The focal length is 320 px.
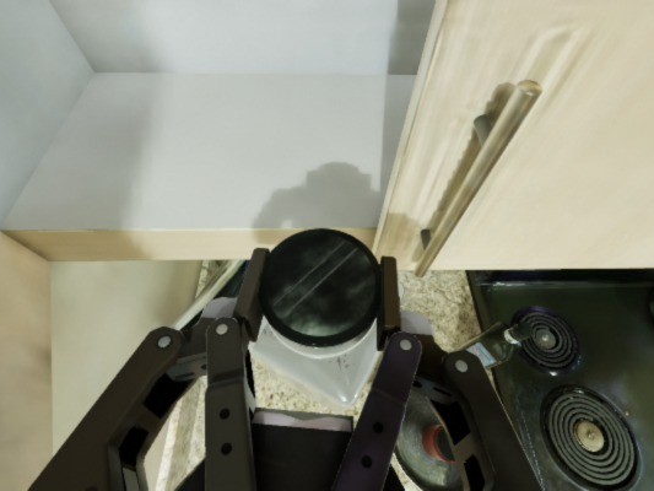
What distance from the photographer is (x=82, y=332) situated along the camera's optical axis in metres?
0.470

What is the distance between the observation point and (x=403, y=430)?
2.638 ft

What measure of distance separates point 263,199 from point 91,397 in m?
0.419

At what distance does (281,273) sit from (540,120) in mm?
190

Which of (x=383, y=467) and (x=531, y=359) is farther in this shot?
(x=531, y=359)

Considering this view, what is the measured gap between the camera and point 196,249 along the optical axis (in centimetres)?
36.9

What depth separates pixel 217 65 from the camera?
0.462m

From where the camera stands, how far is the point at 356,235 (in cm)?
34.6

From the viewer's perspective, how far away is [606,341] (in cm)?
87.0

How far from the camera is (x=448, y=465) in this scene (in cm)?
76.6

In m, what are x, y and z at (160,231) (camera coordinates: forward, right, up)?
(0.335, -0.173, 0.015)

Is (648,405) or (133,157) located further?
(648,405)

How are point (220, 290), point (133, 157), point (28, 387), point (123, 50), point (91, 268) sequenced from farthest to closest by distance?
point (220, 290) → point (91, 268) → point (123, 50) → point (133, 157) → point (28, 387)

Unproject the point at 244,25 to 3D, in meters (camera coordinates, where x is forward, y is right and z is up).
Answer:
(0.417, -0.106, 0.287)

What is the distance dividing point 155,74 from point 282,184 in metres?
0.289

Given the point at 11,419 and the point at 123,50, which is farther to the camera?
the point at 123,50

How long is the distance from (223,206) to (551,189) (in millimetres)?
309

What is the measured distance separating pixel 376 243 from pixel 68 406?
474 mm

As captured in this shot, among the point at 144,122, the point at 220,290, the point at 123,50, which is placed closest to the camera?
the point at 144,122

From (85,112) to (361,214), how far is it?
0.391 m

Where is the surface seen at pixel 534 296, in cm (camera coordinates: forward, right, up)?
(93.7, 61.9, -15.1)

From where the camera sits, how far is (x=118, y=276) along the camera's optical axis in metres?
0.551

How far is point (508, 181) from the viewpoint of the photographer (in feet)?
0.815
